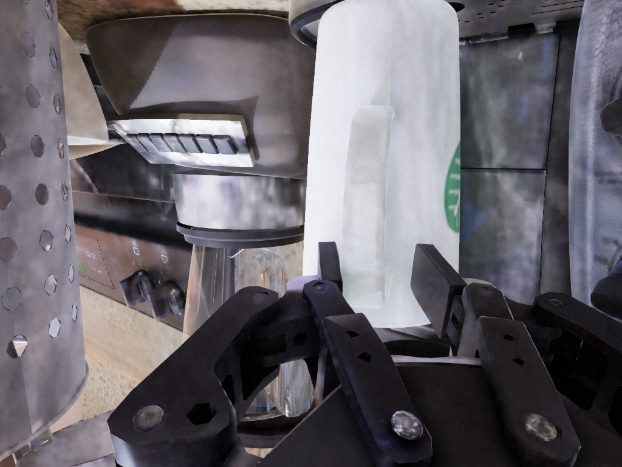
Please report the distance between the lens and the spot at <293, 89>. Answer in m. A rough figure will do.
0.27
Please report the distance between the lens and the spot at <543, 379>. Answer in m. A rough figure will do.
0.08
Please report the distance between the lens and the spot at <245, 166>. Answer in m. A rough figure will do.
0.30
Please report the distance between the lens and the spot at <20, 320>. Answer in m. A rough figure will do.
0.12
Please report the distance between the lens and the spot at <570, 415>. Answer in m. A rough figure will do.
0.08
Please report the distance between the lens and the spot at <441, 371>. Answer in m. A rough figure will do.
0.10
